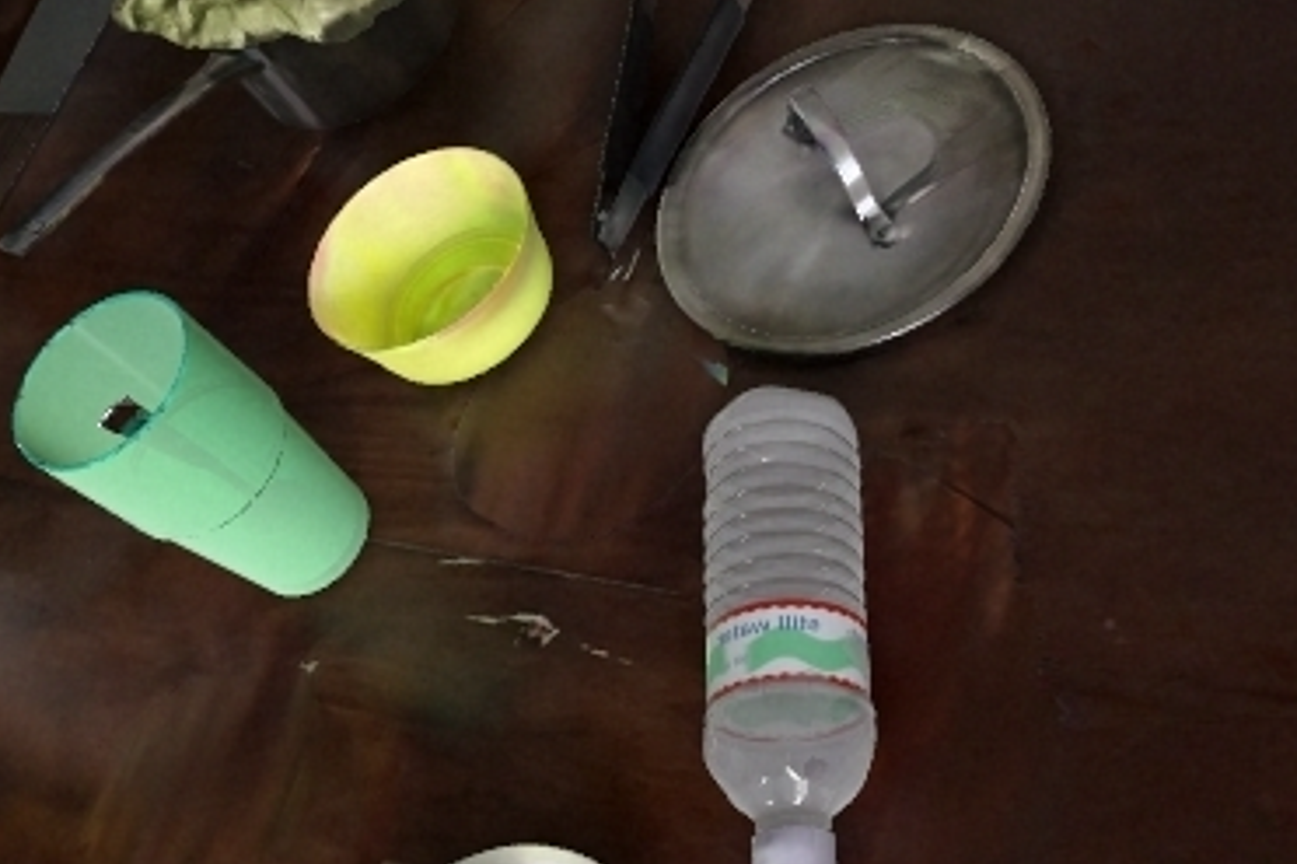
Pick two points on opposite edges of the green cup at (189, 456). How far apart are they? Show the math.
True size: about 15.5 cm
Endpoints: (53, 339), (333, 580)
Size in the image = sqrt((333 - 53)^2 + (580 - 339)^2) = 369 px
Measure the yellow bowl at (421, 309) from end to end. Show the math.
True size: about 11.8 cm
Endpoints: (320, 328), (534, 221)
Size in the image = sqrt((534 - 320)^2 + (328 - 221)^2) = 239 px
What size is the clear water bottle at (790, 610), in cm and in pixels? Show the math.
True size: about 17.1 cm
Endpoints: (790, 388), (790, 825)
Size in the image = 825 - 388 = 437 px
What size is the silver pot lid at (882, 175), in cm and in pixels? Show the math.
True size: about 19.2 cm
Endpoints: (668, 283), (1041, 97)
Size in the image = sqrt((1041 - 668)^2 + (283 - 97)^2) = 417 px
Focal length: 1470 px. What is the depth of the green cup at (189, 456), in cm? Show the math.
Depth = focal length * true size / size in the image = 1470 * 15.5 / 369 = 61.7 cm
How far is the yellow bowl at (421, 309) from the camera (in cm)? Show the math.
Depth = focal length * true size / size in the image = 1470 * 11.8 / 239 = 72.6 cm
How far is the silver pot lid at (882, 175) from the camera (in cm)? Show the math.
Depth = focal length * true size / size in the image = 1470 * 19.2 / 417 = 67.7 cm
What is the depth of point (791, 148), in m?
0.707
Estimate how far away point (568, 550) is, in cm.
65.9
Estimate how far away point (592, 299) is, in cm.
72.0
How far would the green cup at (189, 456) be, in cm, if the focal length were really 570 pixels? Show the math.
Depth = focal length * true size / size in the image = 570 * 15.5 / 369 = 23.9 cm
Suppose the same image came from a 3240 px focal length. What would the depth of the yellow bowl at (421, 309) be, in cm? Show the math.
Depth = focal length * true size / size in the image = 3240 * 11.8 / 239 = 160.0 cm
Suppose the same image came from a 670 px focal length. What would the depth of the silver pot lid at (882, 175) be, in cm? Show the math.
Depth = focal length * true size / size in the image = 670 * 19.2 / 417 = 30.8 cm
